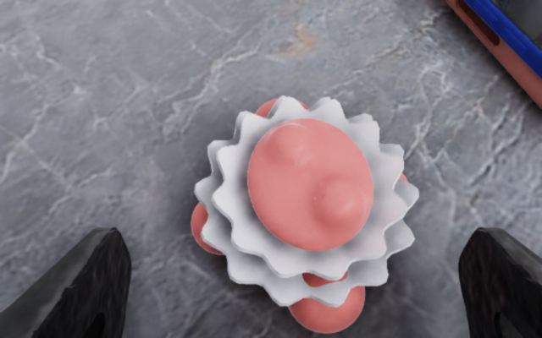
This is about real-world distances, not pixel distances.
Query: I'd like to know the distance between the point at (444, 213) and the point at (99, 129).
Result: approximately 0.116 meters
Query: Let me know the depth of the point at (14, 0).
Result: approximately 0.158 meters
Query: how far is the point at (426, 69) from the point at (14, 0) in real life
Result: approximately 0.159 meters
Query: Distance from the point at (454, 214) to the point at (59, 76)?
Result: approximately 0.142 meters
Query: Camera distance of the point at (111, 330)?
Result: approximately 0.093 meters
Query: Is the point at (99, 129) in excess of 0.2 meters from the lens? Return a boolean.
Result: false
